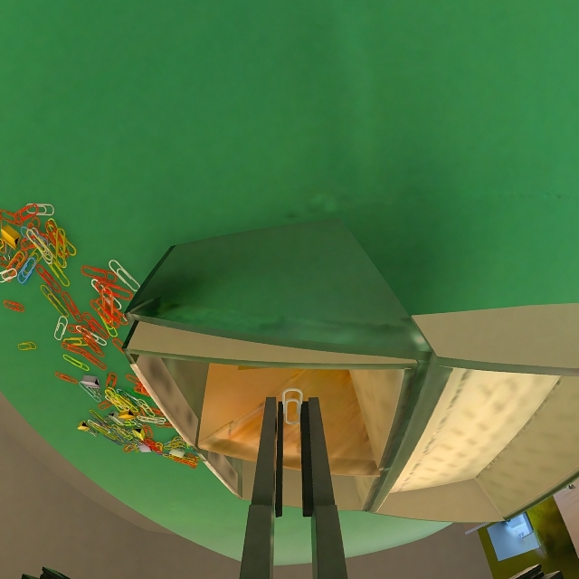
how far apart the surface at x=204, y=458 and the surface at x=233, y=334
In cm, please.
9.8 cm.

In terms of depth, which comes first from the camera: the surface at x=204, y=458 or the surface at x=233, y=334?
The surface at x=233, y=334.

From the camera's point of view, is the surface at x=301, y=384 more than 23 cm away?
No.

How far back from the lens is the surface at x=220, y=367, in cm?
17.4 cm.

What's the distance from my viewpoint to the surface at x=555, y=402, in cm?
9.3 cm.

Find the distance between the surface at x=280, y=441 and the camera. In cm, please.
9.3 cm.

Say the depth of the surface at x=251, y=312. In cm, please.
9.1 cm.

